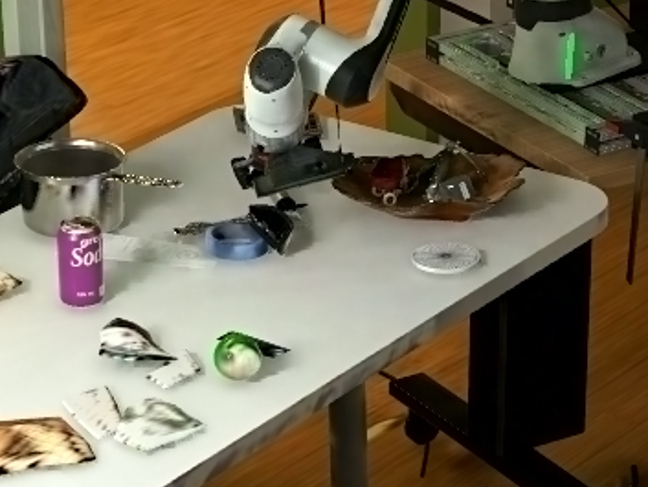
Compare the depth of the point at (x=494, y=346) and the purple soda can at (x=83, y=232); which is closer to the camera?

Between the point at (x=494, y=346) and the purple soda can at (x=83, y=232), the lens is nearest to the purple soda can at (x=83, y=232).

Measure the straight-line distance from the point at (x=44, y=193) to the blue tape roll at (x=256, y=249).

The distance from the point at (x=44, y=193) to the blue tape roll at (x=256, y=249) is 33 cm.

please estimate depth for the point at (x=44, y=193)

The point at (x=44, y=193) is at a depth of 496 cm.

